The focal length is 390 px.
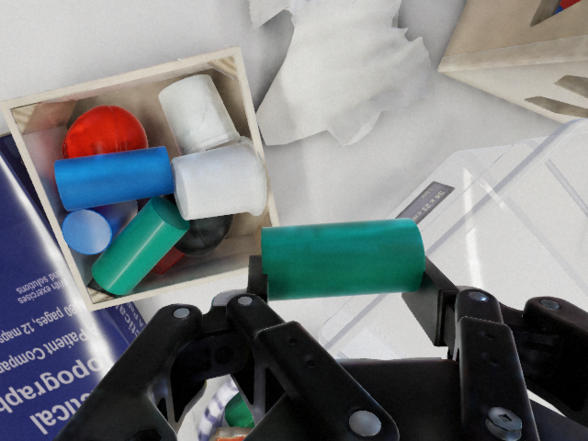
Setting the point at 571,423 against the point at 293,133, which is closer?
the point at 571,423

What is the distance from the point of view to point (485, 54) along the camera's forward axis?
23.6 centimetres

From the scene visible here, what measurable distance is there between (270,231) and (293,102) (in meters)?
0.15

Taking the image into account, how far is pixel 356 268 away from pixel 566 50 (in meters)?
0.14

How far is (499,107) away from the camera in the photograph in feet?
1.00

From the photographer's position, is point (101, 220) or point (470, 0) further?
point (470, 0)

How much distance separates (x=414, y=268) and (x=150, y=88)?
0.21m

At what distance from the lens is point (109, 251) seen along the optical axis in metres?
0.23

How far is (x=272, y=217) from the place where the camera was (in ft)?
0.79

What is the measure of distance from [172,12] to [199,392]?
238mm

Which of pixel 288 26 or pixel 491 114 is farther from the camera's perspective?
pixel 491 114

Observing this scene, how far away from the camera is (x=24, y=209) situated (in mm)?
237

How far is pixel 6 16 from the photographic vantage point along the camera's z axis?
0.24 meters

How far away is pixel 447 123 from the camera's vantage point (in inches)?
11.91

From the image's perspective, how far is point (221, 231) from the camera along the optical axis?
0.847ft

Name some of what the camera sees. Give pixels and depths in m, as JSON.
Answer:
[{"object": "green cylinder block", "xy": [358, 265], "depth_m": 0.145}, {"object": "crumpled white sheet", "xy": [356, 65], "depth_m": 0.252}, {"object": "white cylinder", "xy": [218, 183], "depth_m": 0.217}, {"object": "blue cylinder block", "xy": [73, 175], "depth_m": 0.206}]

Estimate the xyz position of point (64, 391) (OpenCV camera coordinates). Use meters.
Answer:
(-0.169, 0.127, 0.281)

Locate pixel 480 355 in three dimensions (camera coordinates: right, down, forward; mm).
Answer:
(42, 30, 90)
